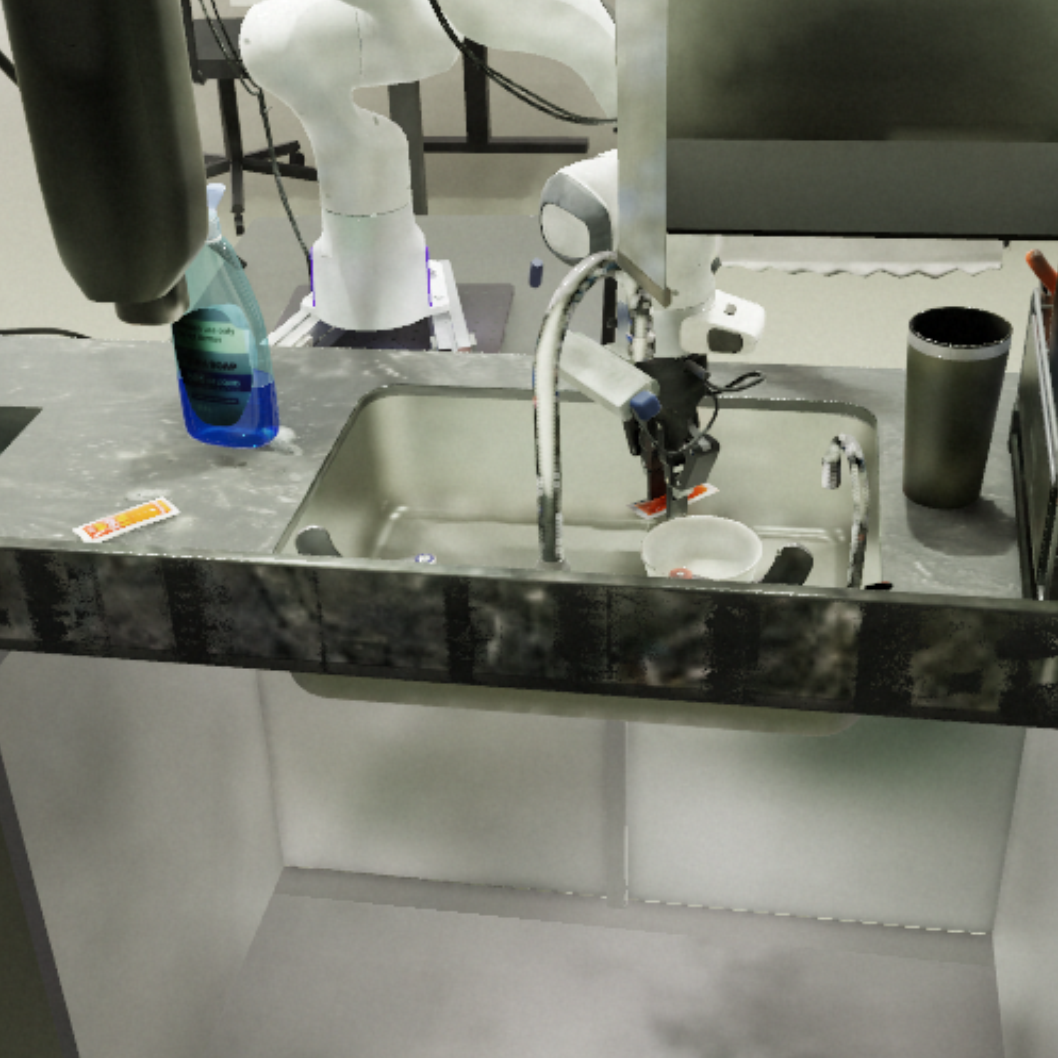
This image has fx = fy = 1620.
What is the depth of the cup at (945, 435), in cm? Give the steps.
Physical size ≈ 17.8 cm
Endpoints: (935, 508), (963, 306)
Size in the image = √((963 - 935)² + (508 - 306)²) = 204 px
Distance = focal length × physical size / size in the image = 1620 × 17.8 / 204 = 141.4 cm
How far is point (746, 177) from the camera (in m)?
1.108
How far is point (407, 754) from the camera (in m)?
2.077
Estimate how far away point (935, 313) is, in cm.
142.2
